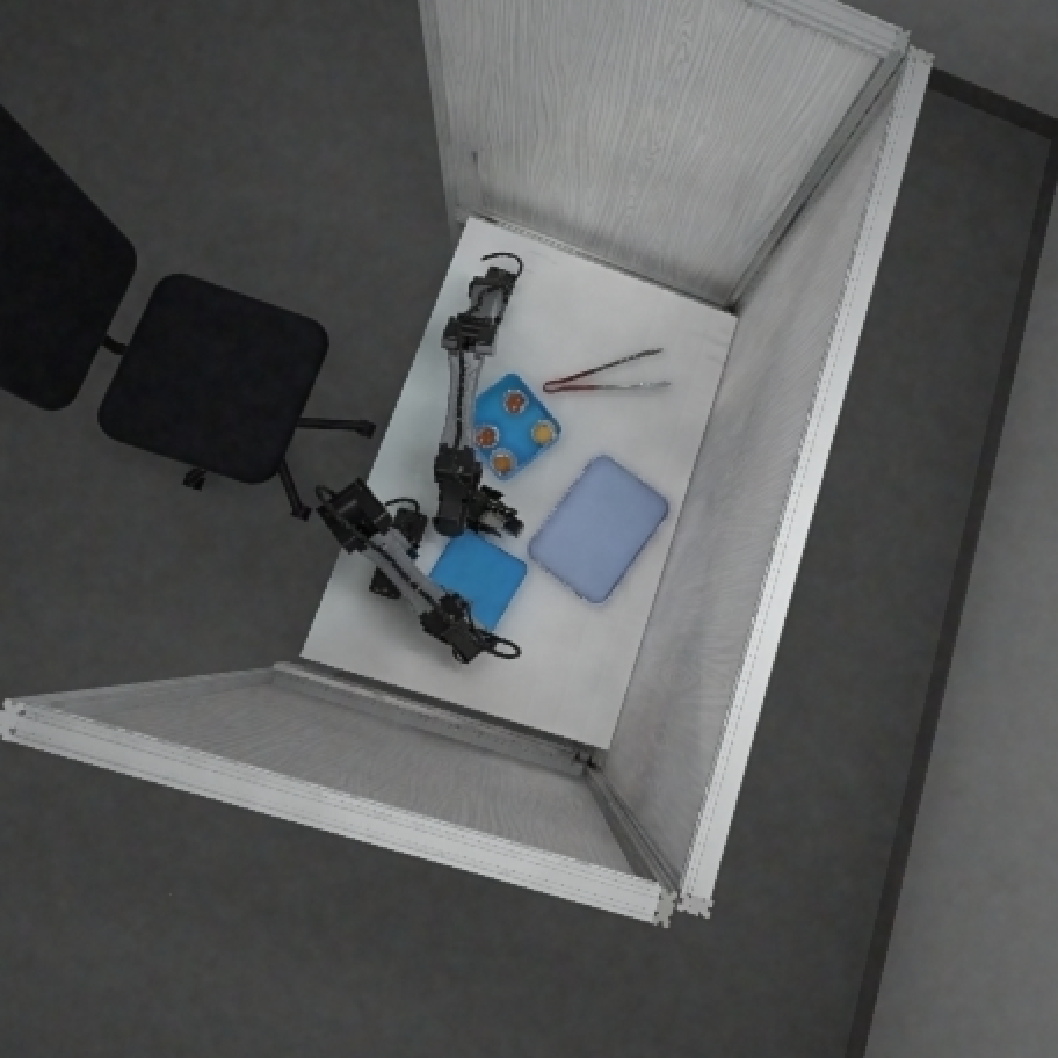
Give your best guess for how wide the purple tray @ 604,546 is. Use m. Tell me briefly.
0.22 metres

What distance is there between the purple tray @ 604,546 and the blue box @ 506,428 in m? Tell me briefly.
Somewhere around 0.36 metres.

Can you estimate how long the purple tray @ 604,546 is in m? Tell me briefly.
Maybe 0.32 metres.

